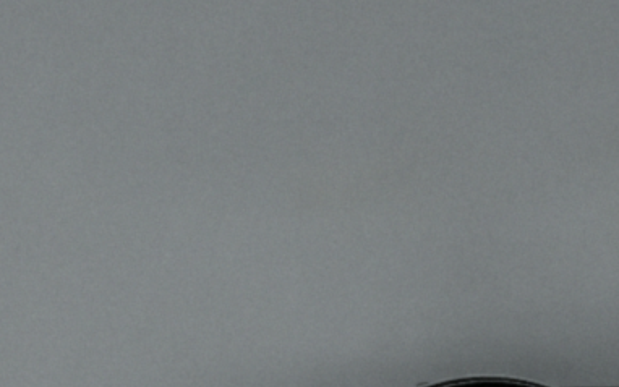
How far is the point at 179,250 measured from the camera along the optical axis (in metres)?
0.187

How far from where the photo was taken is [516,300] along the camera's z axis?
0.182 metres

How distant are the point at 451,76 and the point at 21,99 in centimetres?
6.3

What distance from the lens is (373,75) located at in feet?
0.634

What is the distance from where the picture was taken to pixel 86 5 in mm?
200

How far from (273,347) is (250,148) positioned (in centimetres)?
3.0

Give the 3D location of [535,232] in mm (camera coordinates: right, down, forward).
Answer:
(32, 6, 184)

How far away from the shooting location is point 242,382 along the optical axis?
18.1 centimetres

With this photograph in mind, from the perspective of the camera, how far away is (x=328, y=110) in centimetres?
19.2

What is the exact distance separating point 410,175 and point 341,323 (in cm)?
2.4

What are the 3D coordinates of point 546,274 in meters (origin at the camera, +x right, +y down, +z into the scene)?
(0.034, 0.012, 0.183)

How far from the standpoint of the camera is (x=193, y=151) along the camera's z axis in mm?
192

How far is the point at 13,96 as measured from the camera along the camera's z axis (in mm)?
196

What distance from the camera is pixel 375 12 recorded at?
19.6 cm

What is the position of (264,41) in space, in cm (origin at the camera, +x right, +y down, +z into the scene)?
(-0.7, -2.3, 19.6)
